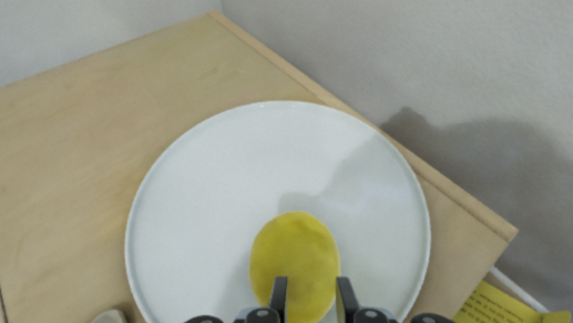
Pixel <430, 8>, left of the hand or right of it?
Right.
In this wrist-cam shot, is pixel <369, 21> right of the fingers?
Yes.
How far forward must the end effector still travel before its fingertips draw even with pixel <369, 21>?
0.235 m.
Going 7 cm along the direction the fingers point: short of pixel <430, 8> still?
Yes.
